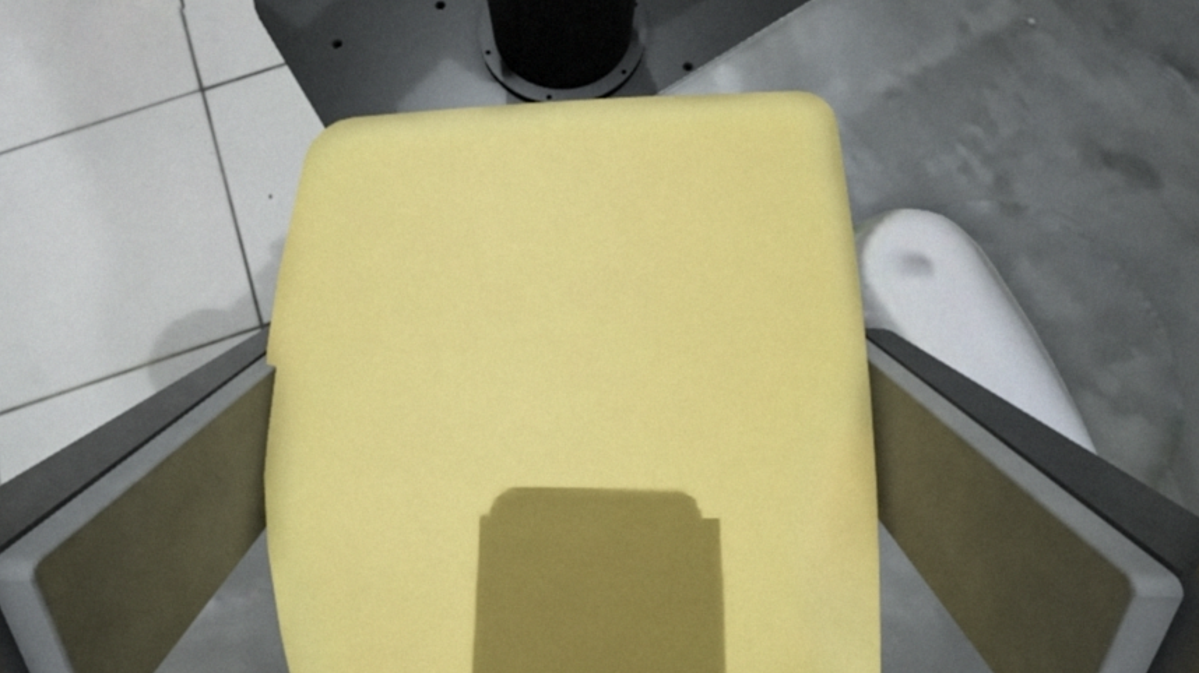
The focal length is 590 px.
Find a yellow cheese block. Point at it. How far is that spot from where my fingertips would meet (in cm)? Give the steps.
Where the fingertips would meet: pixel (577, 388), depth ≈ 8.7 cm
Yellow cheese block: pixel (492, 465), depth ≈ 7.0 cm
Forward = object depth − fingertip depth = 7.0 − 8.7 = -1.7 cm
Right of the fingertips ≈ -1.0 cm
Down from the fingertips ≈ 0.8 cm
Distance = √(forward² + right² + down²) = √((-1.7)² + (-1.0)² + 0.8²) = 2.1 cm
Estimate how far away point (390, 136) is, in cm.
8.0
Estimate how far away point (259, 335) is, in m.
0.08
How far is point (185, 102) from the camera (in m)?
1.11
